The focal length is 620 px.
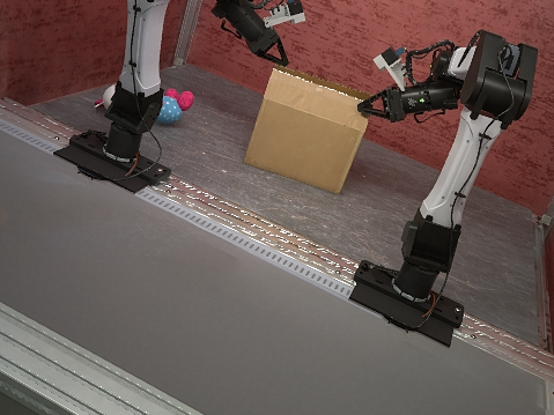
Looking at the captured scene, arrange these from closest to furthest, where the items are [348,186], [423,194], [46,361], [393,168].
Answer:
[46,361]
[348,186]
[423,194]
[393,168]

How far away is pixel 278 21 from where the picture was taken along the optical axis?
4.380 feet

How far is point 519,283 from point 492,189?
0.527 metres

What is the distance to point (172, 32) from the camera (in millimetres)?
1893

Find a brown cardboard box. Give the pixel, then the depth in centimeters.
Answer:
(295,103), 133.9 centimeters

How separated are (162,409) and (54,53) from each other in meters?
0.965

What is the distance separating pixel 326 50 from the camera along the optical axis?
70.95 inches

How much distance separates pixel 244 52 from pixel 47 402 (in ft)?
4.571

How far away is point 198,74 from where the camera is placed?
1.867 m

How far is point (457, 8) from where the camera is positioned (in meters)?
1.635

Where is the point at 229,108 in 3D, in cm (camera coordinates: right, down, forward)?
(-12.9, -27.2, 169.6)

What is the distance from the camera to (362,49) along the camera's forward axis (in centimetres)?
176.3

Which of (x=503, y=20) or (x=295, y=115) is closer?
(x=295, y=115)

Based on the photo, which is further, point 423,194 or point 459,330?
point 423,194

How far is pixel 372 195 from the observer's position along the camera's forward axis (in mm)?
1473

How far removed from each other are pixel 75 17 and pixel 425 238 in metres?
0.936

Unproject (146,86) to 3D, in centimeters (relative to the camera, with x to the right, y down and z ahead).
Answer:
(-23.9, -22.3, 114.0)

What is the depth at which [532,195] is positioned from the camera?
1.746 m
